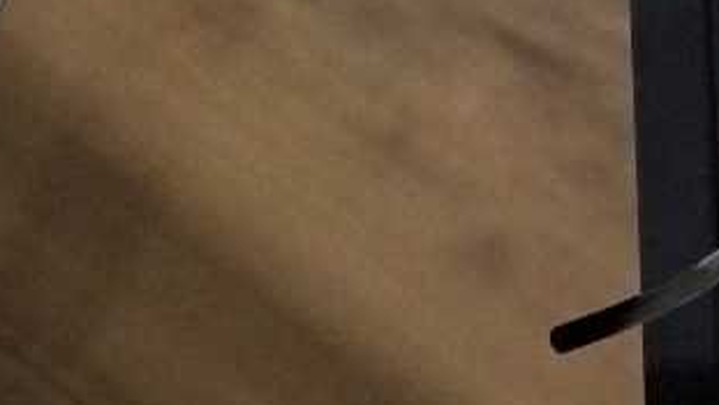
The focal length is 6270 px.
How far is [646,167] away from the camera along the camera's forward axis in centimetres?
134.8

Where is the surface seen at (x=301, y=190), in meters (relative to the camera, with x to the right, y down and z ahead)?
(-0.026, -0.005, 2.773)

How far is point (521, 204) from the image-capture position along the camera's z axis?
8.876 feet

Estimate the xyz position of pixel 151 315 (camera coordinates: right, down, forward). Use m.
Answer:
(-0.092, 0.050, 2.788)

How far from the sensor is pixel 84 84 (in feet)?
9.406

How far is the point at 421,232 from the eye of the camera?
2.728 m

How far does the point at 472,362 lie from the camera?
2.684 meters

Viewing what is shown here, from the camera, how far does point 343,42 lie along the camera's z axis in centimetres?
279.6

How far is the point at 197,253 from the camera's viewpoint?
278.9 cm

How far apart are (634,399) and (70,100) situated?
0.366 meters

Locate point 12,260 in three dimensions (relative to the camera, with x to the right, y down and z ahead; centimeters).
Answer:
(-15.7, 2.6, 284.5)

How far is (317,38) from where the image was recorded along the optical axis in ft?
9.203

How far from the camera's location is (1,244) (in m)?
2.853
